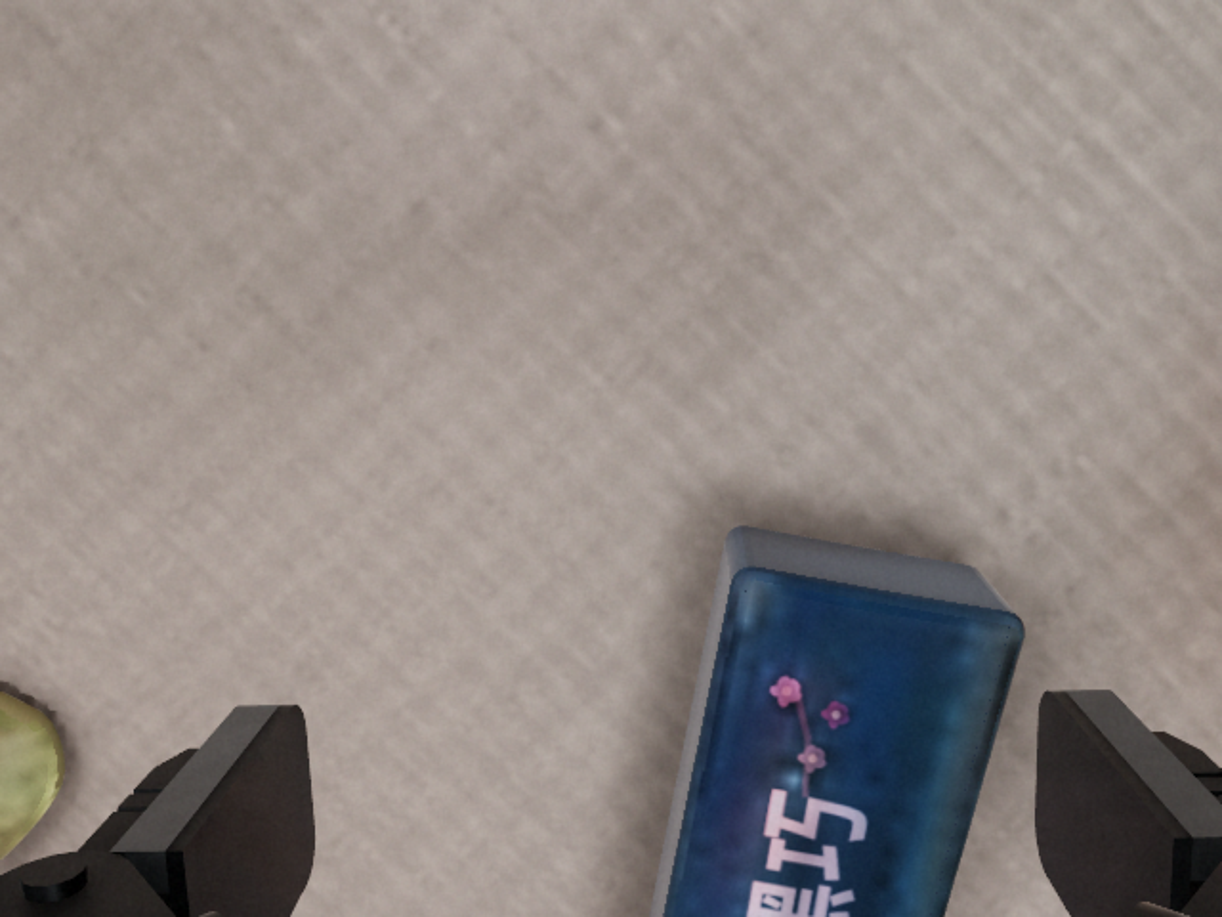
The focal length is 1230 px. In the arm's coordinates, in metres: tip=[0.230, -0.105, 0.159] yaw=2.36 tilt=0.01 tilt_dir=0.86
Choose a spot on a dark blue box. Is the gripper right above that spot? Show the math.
Dark blue box: pixel (883, 734)
Going straight down, the gripper lands at: (663, 511)
Error right in the picture: about 0.040 m
Error up in the picture: about -0.035 m
Picture right, in the arm's axes = (cos(yaw), sin(yaw)) = (cos(2.36), sin(2.36)) = (-0.710, 0.704)
Picture up, in the arm's axes = (-sin(yaw), cos(yaw)) = (-0.704, -0.710)
Move = error right * picture right + error up * picture up = 0.040 * (-0.710, 0.704) + (-0.035) * (-0.704, -0.710) = (-0.004, 0.053) m
Goal = tip + move = (0.230, -0.105) + (-0.004, 0.053) = (0.226, -0.052) m
Length of the move = sqrt((-0.004)^2 + 0.053^2) = 0.053 m
Lined up (within 0.02 m)? 0.053 >= 0.02, so no
